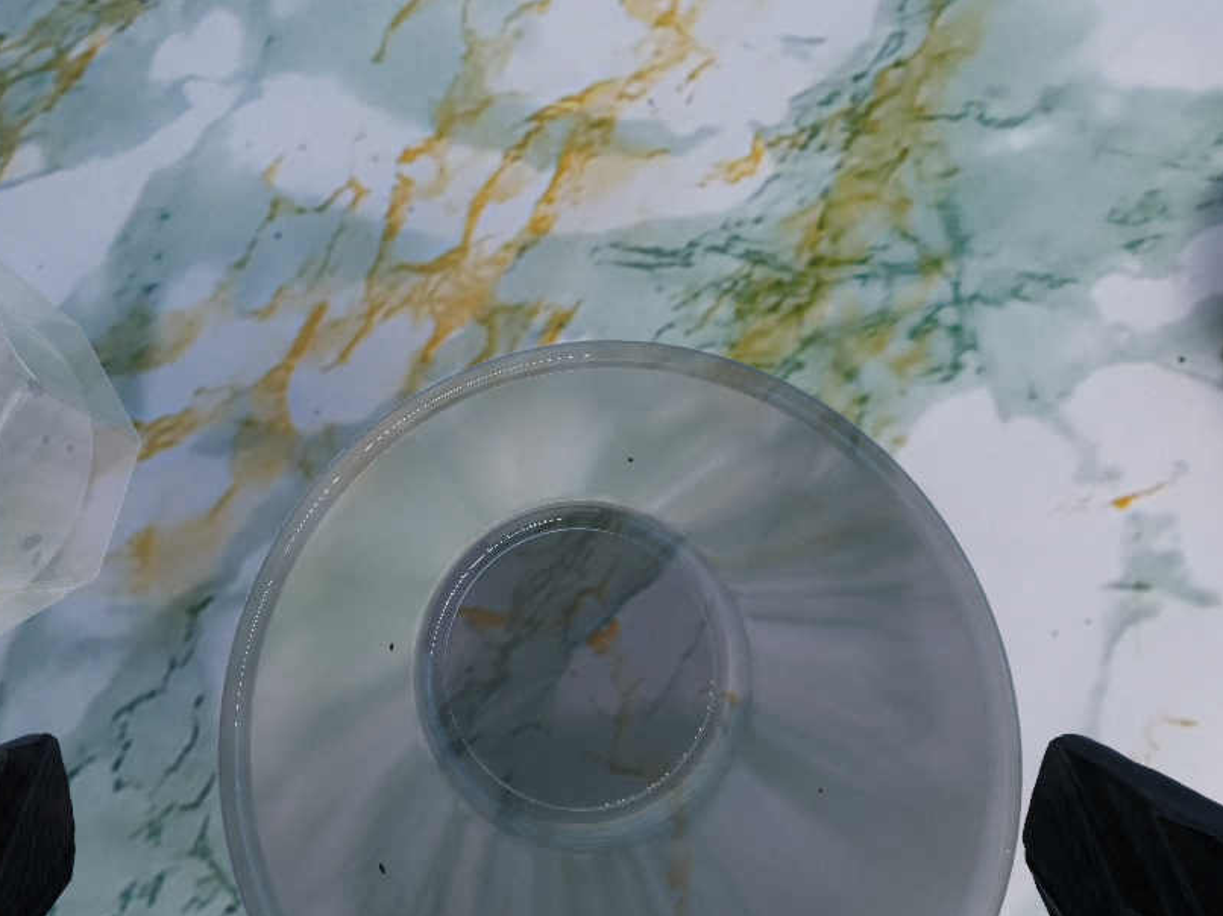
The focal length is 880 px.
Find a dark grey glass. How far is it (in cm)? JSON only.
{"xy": [750, 763], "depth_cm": 13.7}
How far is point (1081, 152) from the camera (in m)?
0.18
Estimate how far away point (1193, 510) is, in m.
0.16
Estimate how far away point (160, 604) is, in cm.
16.0
